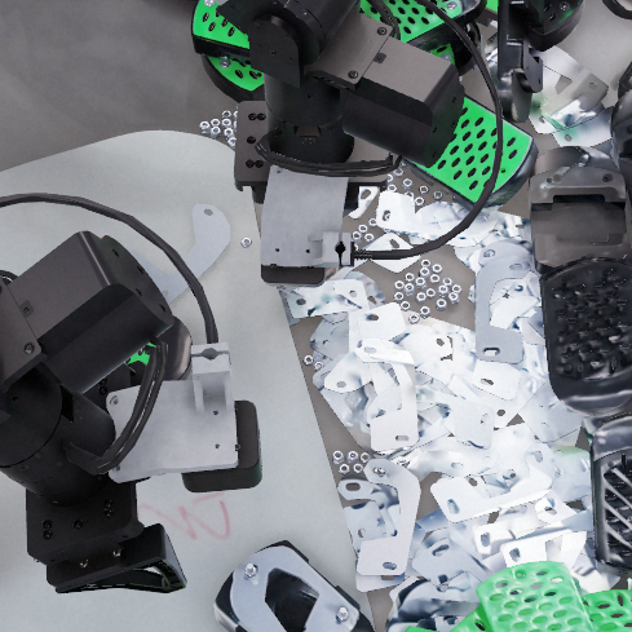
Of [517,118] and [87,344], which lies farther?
[517,118]

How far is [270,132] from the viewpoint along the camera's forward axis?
159.0 cm

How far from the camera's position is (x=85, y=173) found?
1.754 metres

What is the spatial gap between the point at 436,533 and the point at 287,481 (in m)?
0.104

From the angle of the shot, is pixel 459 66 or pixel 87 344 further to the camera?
pixel 459 66

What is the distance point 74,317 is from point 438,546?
0.456 m

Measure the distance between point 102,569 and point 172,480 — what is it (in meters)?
0.326

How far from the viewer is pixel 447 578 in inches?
62.00

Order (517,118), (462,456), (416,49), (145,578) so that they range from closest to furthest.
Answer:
(145,578) → (416,49) → (462,456) → (517,118)

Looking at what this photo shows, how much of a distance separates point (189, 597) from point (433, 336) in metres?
0.250

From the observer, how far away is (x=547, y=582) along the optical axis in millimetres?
1557

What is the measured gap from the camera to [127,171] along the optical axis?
1.754m

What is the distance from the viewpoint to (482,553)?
1.588 meters

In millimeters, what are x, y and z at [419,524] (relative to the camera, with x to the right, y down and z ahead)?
(67, 135, 1603)

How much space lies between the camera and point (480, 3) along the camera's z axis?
5.748 ft

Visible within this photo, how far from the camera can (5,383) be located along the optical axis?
1203 millimetres

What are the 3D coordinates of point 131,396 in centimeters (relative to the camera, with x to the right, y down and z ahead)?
(-9.8, 4.2, 130.4)
